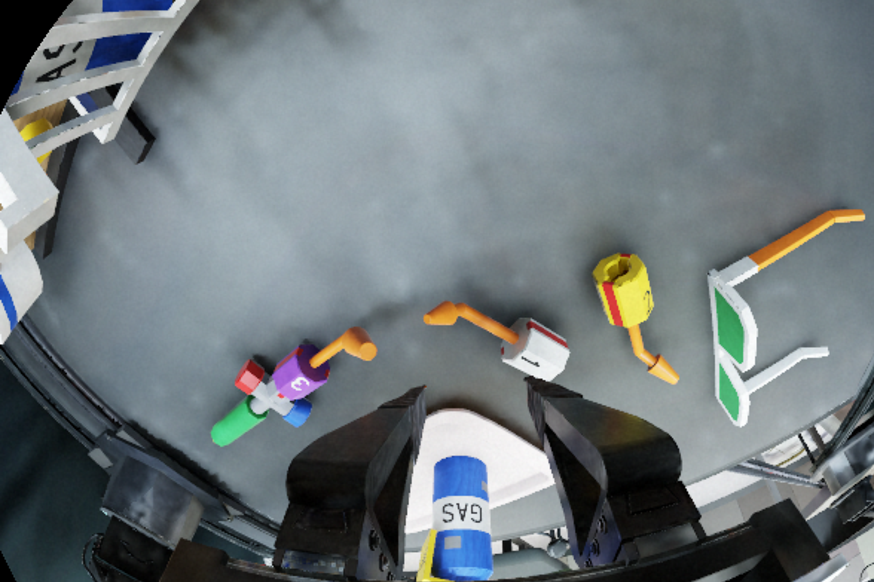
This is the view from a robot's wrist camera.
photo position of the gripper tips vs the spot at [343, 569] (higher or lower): Higher
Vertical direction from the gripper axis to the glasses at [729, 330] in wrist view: Up
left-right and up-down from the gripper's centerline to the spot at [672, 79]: 83 mm right, then 131 mm up
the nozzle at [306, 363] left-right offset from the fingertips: 91 mm left
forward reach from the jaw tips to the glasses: 25 mm
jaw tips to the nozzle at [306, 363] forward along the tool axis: 37 mm
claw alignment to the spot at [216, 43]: 107 mm left, then 154 mm up
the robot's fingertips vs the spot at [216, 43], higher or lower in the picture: Lower
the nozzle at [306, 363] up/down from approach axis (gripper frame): 11 mm down
